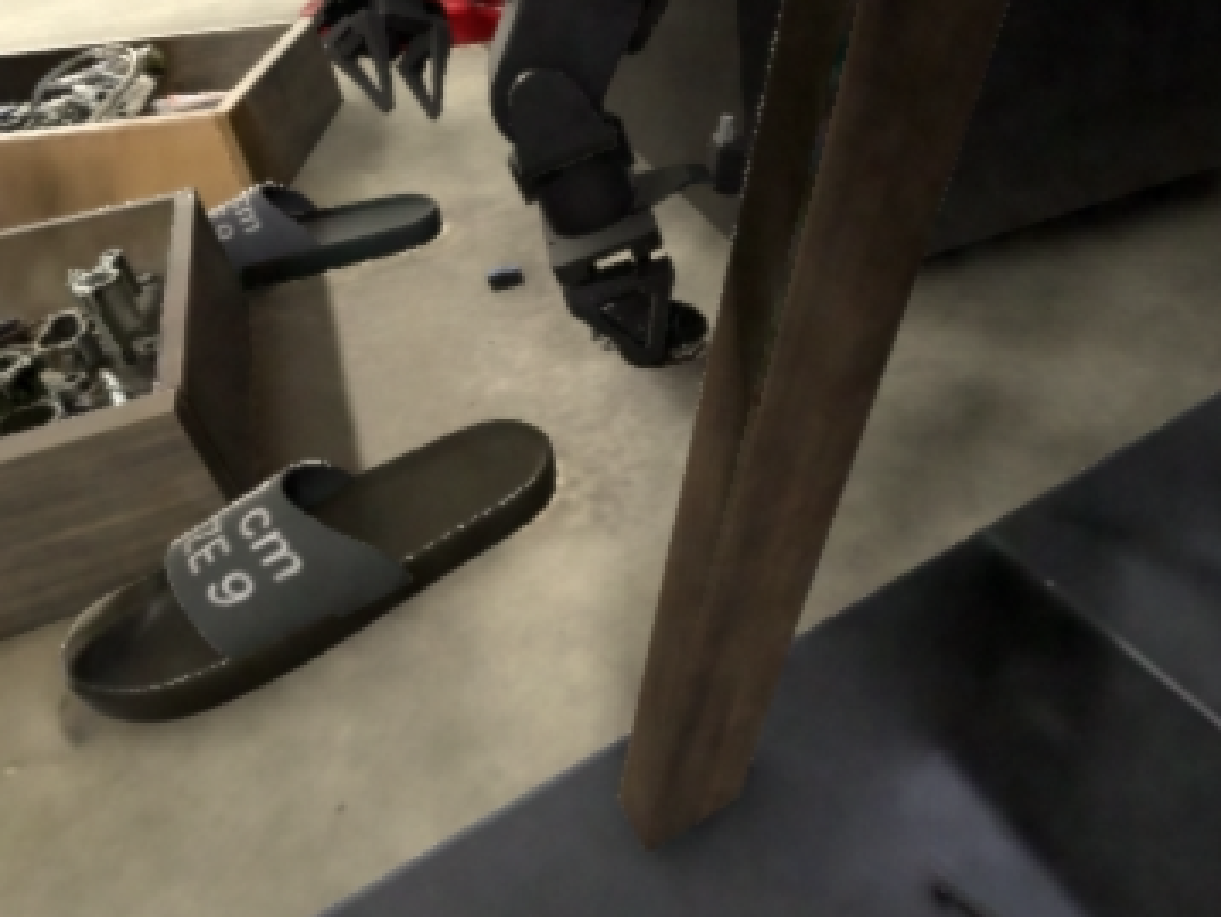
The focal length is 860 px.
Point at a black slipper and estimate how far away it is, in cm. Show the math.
Pixel: (390, 540)
Endpoints: (259, 487), (352, 633)
Size in pixels = sqrt((352 - 259)^2 + (633 - 487)^2) = 173 px
Actual size ≈ 9.0 cm
Distance = focal length * actual size / size in pixels = 860 * 9.0 / 173 = 44.7 cm
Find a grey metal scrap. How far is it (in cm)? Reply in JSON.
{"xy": [18, 383], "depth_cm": 54.2}
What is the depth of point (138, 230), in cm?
67.8
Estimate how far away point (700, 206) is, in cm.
72.4
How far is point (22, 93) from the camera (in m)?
1.134
